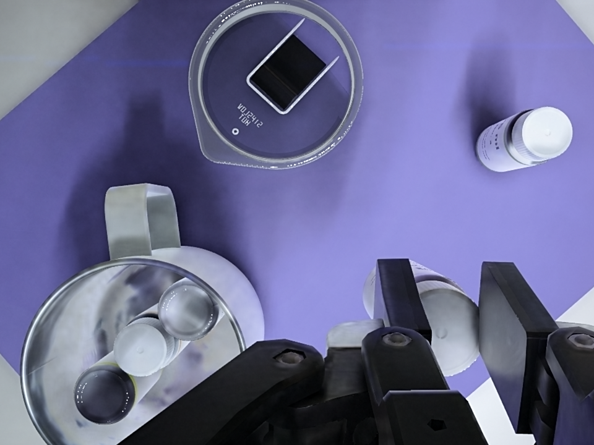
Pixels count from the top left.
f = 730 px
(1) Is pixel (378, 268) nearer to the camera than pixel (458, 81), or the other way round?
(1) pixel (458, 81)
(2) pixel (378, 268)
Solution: 2
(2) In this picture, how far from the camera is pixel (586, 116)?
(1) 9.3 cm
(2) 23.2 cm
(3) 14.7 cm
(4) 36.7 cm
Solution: 4
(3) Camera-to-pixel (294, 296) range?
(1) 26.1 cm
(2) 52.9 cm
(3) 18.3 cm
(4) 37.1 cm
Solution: 4
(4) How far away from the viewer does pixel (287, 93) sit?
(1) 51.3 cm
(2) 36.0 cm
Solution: 2
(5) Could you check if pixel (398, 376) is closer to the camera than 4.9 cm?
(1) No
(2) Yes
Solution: 1
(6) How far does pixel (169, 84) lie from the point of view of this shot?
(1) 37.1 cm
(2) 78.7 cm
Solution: 1
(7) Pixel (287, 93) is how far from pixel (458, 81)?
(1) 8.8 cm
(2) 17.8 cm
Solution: 1
